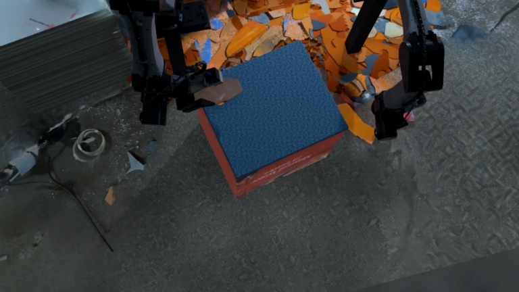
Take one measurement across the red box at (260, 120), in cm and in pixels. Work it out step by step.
True size ≈ 39.9 cm
Opposite edges: (210, 144), (327, 89)
Size in pixels = sqrt((327 - 210)^2 + (144 - 89)^2) = 129 px
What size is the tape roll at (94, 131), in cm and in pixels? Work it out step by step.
True size ≈ 9.2 cm
Opposite edges: (81, 132), (101, 152)
Size in pixels = sqrt((101 - 81)^2 + (152 - 132)^2) = 28 px
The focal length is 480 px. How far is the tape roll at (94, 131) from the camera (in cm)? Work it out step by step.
Distance from the camera = focal length * true size / size in pixels = 480 * 9.2 / 28 = 157.7 cm
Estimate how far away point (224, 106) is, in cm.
134.4
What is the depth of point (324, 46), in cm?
174.0
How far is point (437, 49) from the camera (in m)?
1.170
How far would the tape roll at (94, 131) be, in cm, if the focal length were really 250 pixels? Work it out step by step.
Distance from the camera = focal length * true size / size in pixels = 250 * 9.2 / 28 = 82.1 cm
